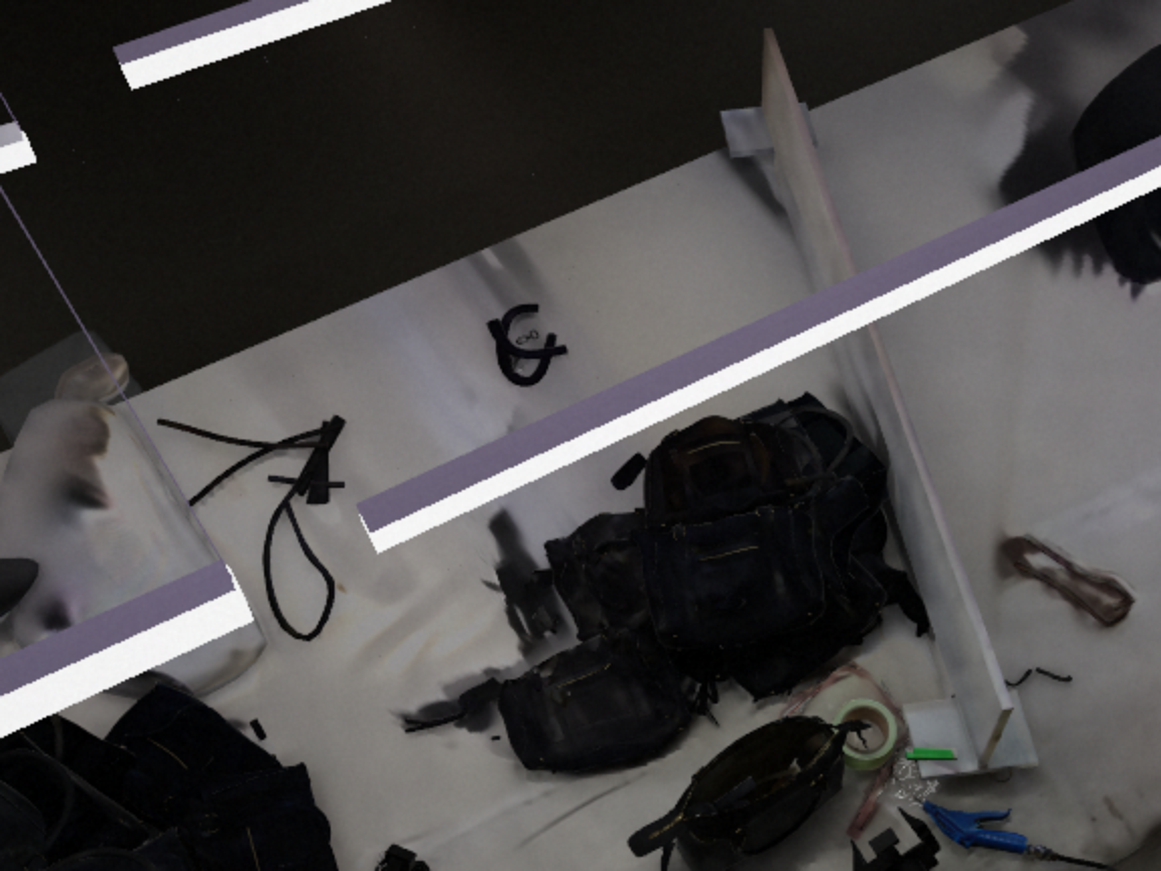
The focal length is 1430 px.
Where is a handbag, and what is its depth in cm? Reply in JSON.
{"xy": [595, 722], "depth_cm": 251.1}
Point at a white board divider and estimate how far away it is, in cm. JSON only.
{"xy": [948, 603], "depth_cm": 242.0}
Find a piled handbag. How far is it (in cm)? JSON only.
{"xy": [621, 593], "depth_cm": 255.0}
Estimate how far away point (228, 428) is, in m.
2.945
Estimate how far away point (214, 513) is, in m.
2.829
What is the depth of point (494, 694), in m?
2.578
